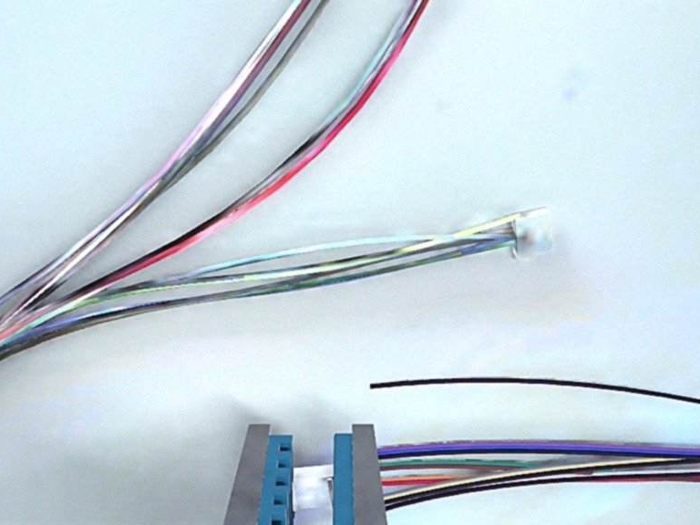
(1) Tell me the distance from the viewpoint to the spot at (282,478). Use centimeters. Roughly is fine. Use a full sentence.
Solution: From the lens, the spot at (282,478) is about 11 centimeters away.
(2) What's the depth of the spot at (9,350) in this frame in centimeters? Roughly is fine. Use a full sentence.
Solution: From the viewpoint of this photo, the spot at (9,350) is 13 centimeters away.
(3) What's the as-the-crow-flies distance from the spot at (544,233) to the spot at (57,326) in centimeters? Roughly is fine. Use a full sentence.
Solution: Between the spot at (544,233) and the spot at (57,326), the distance is 8 centimeters.
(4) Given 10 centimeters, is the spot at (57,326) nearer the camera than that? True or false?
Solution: False
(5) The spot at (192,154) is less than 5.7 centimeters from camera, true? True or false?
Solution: False
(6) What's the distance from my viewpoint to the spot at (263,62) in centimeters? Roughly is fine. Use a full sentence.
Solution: The z-distance from the camera to the spot at (263,62) is 11 centimeters.
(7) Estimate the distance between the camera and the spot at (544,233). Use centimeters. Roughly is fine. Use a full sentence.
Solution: Relative to the camera, the spot at (544,233) sits at a depth of 13 centimeters.
